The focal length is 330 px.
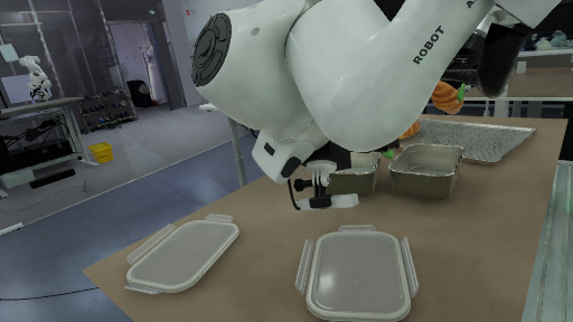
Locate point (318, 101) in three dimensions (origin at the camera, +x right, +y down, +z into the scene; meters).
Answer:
(0.024, -0.046, 0.254)

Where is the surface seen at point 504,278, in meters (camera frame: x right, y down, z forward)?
(0.291, 0.158, 0.444)

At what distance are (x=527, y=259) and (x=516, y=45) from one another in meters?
0.389

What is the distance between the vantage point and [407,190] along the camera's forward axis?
0.680m

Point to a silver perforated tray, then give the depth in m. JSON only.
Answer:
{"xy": [523, 135], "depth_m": 0.936}

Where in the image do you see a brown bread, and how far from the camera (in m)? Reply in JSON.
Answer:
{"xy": [450, 104], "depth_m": 0.812}

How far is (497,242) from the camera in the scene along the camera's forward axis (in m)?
0.518

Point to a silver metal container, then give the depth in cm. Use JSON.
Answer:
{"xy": [430, 170], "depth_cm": 79.6}

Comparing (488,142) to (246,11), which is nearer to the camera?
(246,11)

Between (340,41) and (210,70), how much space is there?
113 millimetres

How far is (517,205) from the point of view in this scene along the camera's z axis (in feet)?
1.998

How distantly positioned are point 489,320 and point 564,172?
82.4 centimetres

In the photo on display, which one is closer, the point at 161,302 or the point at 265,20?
the point at 265,20

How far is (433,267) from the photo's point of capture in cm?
48.2

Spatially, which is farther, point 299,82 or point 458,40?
point 299,82

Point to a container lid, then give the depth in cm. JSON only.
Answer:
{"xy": [174, 248], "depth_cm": 59.9}

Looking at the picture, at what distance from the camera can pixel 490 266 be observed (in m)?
0.469

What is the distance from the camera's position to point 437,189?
25.37 inches

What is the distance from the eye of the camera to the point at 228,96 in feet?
0.980

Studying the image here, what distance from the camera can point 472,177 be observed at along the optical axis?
0.739 metres

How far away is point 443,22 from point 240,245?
49.5 cm
